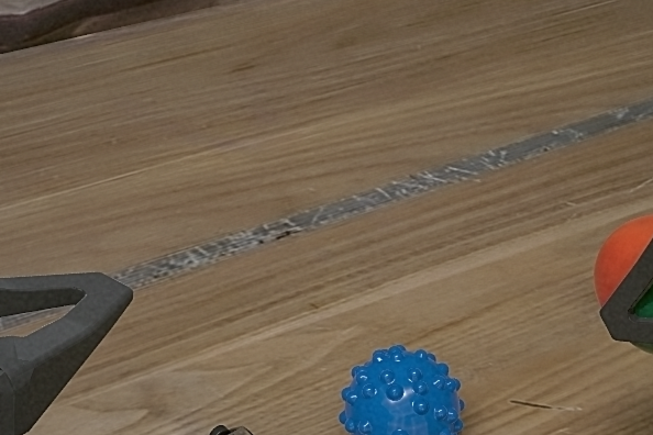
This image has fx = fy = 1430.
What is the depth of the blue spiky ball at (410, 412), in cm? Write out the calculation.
Real size: about 5.7 cm
Opposite edges: (349, 386), (457, 432)
Size in pixels = sqrt((457 - 349)^2 + (432 - 386)^2) = 117 px
Depth = focal length * real size / size in pixels = 1430 * 5.7 / 117 = 69.7 cm
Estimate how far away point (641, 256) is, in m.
0.57
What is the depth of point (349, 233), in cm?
86.1
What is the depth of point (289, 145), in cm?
92.8
